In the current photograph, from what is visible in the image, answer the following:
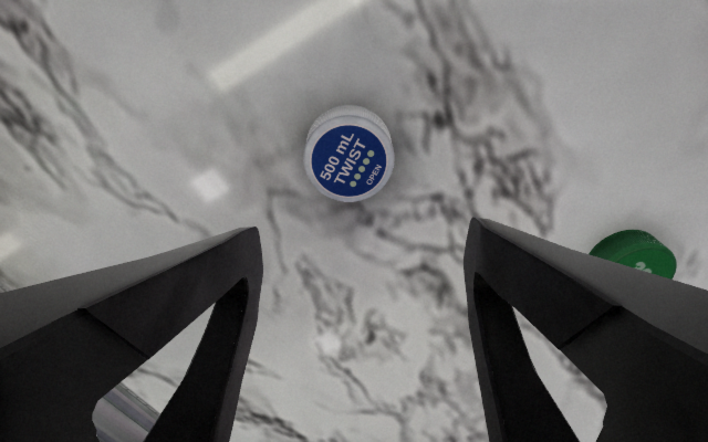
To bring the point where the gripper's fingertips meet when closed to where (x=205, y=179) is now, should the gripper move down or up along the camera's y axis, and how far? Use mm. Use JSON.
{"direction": "up", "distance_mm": 23}

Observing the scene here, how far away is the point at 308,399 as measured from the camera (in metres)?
0.208

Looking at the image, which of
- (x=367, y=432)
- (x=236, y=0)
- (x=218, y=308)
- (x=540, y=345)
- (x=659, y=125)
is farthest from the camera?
(x=367, y=432)

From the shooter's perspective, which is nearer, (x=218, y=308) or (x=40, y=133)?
(x=218, y=308)

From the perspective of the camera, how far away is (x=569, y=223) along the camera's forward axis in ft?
0.522

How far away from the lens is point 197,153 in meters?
0.143

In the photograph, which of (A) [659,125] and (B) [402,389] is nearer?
(A) [659,125]

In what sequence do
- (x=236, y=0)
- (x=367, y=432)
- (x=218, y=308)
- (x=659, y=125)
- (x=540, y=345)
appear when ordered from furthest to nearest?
(x=367, y=432), (x=540, y=345), (x=659, y=125), (x=236, y=0), (x=218, y=308)

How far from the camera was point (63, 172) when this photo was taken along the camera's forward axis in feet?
0.480

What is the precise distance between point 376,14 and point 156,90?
7.6 cm

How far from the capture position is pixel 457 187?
151 millimetres

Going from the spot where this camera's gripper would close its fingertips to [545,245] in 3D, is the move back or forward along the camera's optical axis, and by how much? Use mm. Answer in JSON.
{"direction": "back", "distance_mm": 33}

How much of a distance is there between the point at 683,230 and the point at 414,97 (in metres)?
0.125

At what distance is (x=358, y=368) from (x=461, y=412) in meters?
0.066

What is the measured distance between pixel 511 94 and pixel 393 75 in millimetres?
41

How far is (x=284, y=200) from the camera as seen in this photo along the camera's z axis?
15.3 centimetres

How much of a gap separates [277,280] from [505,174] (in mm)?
102

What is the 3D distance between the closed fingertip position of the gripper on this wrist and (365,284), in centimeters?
7.6

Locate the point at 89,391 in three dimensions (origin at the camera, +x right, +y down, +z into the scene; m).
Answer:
(-0.026, 0.017, 0.040)

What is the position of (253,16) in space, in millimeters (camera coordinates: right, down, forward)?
(-31, -63, 122)

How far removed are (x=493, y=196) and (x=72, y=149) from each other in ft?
0.511

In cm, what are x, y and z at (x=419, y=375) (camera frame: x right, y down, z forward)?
(3.3, 7.8, 20.0)

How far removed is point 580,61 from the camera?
0.426 feet

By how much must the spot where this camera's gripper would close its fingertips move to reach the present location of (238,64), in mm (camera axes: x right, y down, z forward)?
(-38, -58, 30)

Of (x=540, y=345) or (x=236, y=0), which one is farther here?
(x=540, y=345)

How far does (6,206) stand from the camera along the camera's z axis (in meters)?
0.152

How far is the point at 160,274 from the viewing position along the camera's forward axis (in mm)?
52
